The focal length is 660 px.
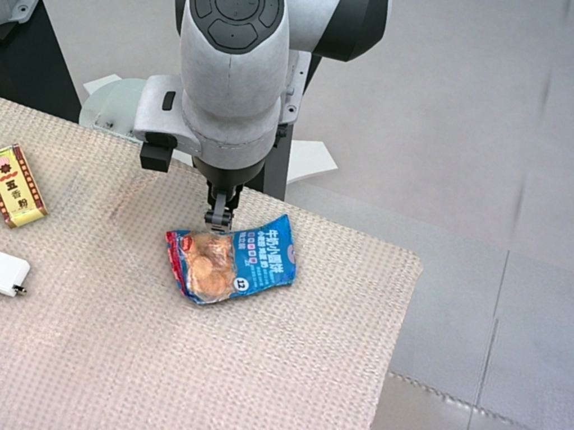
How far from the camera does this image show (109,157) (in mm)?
1025

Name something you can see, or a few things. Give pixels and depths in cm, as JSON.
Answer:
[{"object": "blue snack bag", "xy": [217, 260], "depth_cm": 91.2}]

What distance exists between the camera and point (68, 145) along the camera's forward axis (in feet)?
3.379

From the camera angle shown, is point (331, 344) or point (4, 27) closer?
point (331, 344)

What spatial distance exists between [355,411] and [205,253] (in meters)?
0.295

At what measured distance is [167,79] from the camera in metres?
0.616

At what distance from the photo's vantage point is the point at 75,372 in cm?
87.5

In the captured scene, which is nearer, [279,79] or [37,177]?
[279,79]

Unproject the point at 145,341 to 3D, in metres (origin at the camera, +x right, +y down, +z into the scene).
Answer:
(-0.194, 0.173, 0.899)

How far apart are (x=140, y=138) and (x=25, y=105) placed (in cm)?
76.9

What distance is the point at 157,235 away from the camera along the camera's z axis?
97.1cm

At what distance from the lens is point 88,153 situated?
102.5 centimetres

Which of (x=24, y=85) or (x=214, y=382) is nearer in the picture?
(x=214, y=382)

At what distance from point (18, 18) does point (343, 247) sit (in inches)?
26.74

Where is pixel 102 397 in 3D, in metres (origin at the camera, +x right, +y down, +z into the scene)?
(-0.242, 0.239, 0.863)

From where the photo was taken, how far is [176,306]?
0.924m

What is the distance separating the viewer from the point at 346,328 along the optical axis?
92.5 centimetres

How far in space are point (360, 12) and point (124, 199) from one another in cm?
56.4
